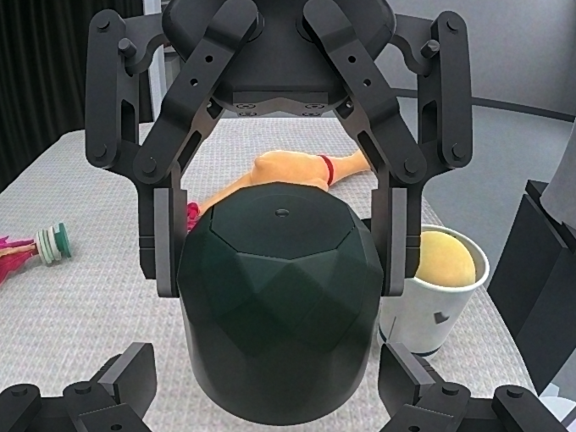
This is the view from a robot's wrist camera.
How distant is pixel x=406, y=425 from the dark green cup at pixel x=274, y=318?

0.05 meters.

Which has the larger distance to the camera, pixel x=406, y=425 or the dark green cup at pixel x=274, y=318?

The dark green cup at pixel x=274, y=318.

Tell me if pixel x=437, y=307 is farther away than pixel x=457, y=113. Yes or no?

Yes.

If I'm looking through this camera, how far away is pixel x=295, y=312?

0.10 meters.

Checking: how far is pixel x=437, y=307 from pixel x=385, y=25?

0.17 meters.

